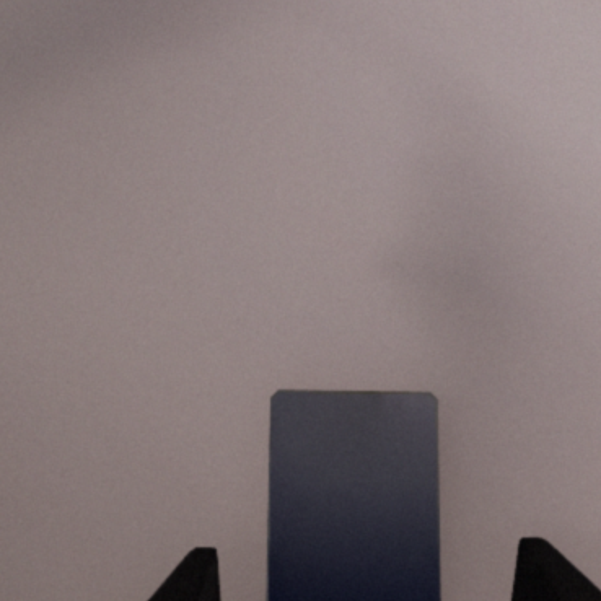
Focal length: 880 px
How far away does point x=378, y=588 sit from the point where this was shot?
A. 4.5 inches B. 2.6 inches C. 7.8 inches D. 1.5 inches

A

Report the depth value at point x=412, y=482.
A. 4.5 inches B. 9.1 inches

A

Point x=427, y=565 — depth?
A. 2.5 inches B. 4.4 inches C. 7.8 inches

B

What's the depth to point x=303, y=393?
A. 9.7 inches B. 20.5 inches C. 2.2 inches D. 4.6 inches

D

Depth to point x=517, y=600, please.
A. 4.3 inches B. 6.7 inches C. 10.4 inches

A

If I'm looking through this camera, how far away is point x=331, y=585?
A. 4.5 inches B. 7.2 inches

A

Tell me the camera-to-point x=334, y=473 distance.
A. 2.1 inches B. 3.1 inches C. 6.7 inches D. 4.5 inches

D

